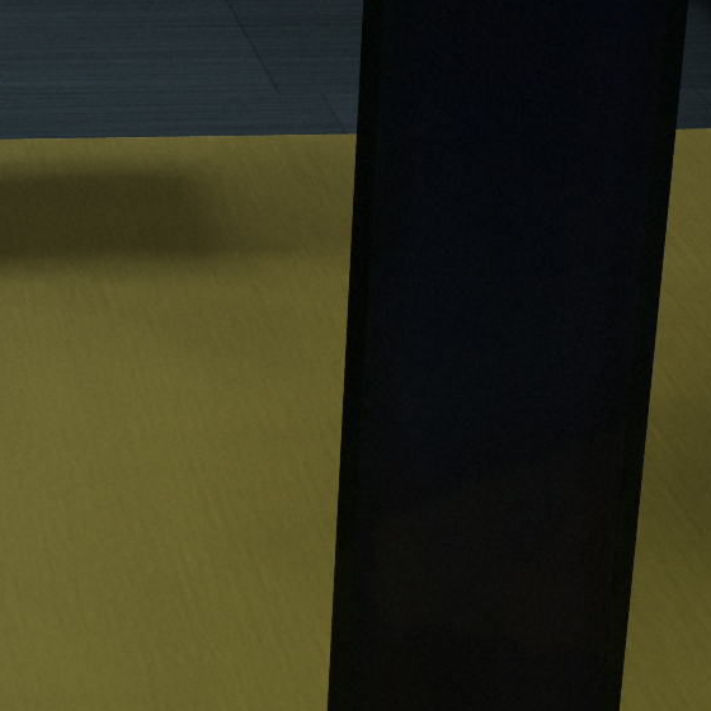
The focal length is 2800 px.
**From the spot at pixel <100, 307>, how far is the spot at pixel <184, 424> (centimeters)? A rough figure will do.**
about 9cm

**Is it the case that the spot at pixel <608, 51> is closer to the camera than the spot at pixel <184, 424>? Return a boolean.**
true

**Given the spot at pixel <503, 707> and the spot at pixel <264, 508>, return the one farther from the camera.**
the spot at pixel <264, 508>

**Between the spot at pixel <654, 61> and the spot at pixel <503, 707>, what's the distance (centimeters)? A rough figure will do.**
about 10cm

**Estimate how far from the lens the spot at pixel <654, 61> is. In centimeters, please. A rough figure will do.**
about 36cm

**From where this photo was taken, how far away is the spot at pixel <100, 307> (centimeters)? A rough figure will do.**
about 89cm

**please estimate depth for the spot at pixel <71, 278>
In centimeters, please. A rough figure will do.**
about 91cm

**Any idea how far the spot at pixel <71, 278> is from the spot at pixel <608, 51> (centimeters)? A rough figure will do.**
about 57cm

